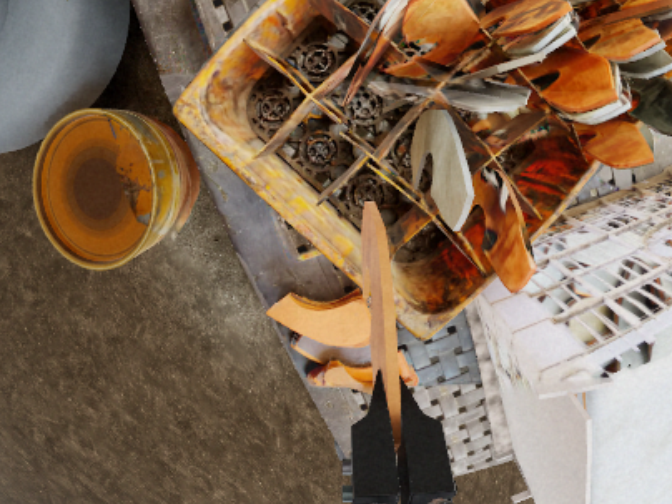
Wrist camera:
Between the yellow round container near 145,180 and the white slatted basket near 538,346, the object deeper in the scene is the yellow round container.
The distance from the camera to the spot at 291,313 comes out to 38.2cm.
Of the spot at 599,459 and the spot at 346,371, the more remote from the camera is the spot at 346,371.
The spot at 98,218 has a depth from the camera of 61.7cm.
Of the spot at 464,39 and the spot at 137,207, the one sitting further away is the spot at 137,207.
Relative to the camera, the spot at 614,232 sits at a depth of 31.0cm.
